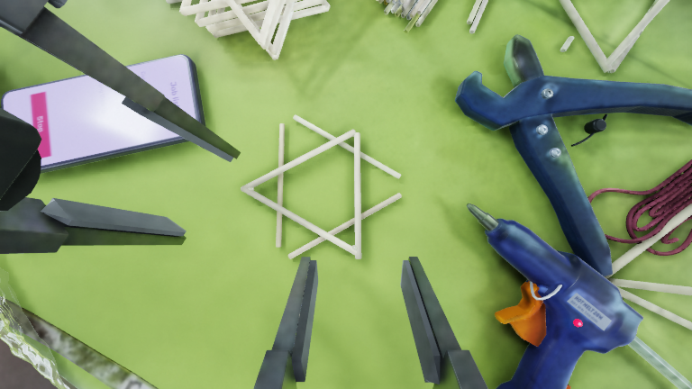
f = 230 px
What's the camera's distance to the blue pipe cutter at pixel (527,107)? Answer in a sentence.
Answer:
The blue pipe cutter at pixel (527,107) has a depth from the camera of 17.3 centimetres.
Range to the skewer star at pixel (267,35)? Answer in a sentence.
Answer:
The distance from the camera to the skewer star at pixel (267,35) is 16.6 centimetres.
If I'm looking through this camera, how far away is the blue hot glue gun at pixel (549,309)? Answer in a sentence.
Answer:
The blue hot glue gun at pixel (549,309) is at a depth of 16.0 centimetres.
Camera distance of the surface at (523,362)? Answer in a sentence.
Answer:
The image puts the surface at (523,362) at a depth of 16.5 centimetres.
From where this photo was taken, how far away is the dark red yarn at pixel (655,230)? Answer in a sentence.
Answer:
Relative to the camera, the dark red yarn at pixel (655,230) sits at a depth of 17.4 centimetres.
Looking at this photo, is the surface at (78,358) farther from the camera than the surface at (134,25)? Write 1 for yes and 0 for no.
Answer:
0
